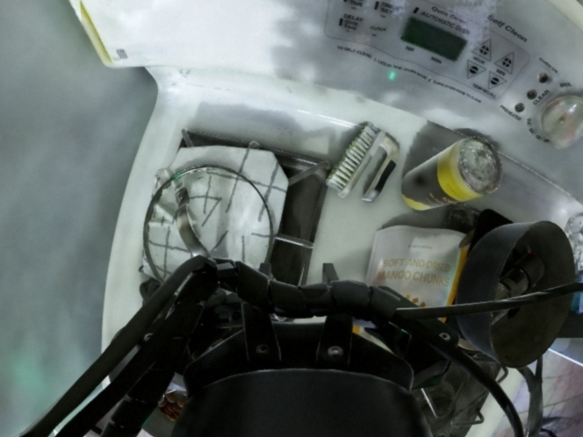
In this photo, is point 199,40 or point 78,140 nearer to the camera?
point 199,40

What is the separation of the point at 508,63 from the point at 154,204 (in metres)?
0.381

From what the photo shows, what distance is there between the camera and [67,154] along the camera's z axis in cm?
24.3

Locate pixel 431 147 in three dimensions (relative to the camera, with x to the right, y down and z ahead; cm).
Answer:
(19.1, -9.7, 31.5)

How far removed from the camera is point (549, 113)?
0.395 feet

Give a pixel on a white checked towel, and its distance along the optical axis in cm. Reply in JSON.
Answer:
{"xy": [271, 183], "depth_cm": 29.2}

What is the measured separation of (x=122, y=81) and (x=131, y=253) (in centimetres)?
26.0

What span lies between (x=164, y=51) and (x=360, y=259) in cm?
33.0

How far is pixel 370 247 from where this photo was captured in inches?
13.03

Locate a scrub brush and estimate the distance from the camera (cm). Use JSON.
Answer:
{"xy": [350, 164], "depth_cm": 30.5}

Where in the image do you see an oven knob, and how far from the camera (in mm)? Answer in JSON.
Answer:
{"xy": [560, 121], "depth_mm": 117}

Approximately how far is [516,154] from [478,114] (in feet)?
0.226

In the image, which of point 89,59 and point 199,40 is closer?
point 199,40

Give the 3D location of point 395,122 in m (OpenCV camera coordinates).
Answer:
(0.131, -0.122, 0.299)

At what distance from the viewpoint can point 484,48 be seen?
11.8 cm

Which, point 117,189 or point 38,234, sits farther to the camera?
point 117,189

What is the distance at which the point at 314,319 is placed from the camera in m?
0.328

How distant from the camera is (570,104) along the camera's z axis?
0.332ft

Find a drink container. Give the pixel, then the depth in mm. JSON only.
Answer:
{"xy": [457, 175], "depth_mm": 190}

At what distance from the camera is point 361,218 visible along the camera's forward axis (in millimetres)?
334

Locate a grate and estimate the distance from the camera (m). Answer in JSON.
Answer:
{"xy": [440, 433], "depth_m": 0.267}

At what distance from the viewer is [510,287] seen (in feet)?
0.745
